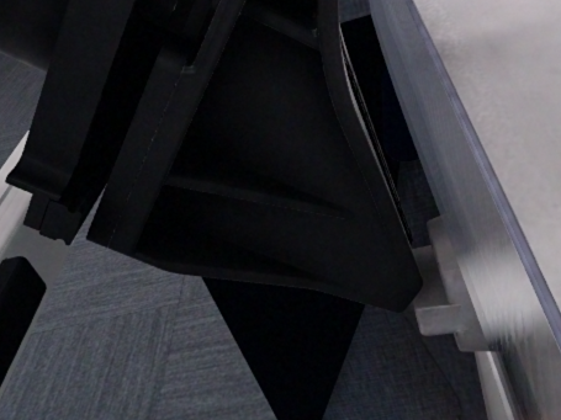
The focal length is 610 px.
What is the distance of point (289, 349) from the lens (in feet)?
1.545

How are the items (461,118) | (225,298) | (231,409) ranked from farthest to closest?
1. (231,409)
2. (225,298)
3. (461,118)

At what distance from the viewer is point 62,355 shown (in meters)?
1.086

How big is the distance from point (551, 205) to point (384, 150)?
0.839ft

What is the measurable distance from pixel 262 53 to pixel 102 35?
0.114 feet

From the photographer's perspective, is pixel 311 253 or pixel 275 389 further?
pixel 275 389

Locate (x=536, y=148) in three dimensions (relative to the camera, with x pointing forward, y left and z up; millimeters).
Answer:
(119, -50, 12)

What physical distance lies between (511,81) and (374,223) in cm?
4.6

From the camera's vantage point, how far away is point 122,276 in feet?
3.963

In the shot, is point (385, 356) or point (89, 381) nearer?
point (385, 356)

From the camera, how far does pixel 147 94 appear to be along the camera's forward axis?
116mm

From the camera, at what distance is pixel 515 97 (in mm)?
134

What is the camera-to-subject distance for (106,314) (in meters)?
1.134

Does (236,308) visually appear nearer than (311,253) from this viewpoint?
No

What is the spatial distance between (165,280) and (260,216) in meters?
1.037

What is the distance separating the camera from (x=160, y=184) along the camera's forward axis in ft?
0.414

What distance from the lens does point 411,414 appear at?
53.0cm

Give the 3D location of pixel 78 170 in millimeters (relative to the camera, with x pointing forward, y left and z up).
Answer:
(128, 43, 8)

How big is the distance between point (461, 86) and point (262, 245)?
62 millimetres

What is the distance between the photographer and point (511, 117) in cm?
12.9

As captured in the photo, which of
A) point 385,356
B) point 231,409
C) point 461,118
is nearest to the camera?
point 461,118

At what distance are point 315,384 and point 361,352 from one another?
48 millimetres

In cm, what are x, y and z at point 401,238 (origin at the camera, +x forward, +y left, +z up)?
(15.4, -3.0, -0.7)
